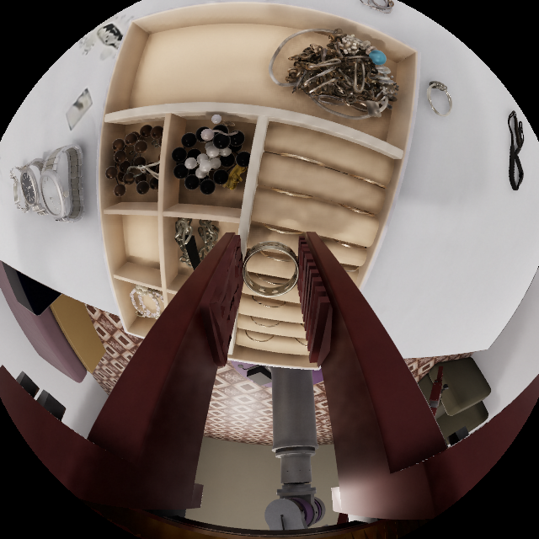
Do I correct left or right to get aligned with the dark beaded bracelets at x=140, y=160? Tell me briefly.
Left, judging by the image.
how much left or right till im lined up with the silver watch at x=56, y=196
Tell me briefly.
Roughly 13.7 cm to the left.
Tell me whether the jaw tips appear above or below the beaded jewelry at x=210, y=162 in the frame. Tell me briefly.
In the frame, the jaw tips are below the beaded jewelry at x=210, y=162.
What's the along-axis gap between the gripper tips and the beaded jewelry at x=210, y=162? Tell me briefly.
About 1.8 cm along the axis.
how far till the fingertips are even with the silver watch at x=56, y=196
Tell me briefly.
Something like 1.1 cm.
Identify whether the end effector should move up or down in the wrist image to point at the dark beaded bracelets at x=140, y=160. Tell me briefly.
Up from the camera's view.
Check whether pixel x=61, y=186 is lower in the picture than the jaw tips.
No.
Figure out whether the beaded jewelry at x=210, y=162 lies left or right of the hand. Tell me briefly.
Easy: left.
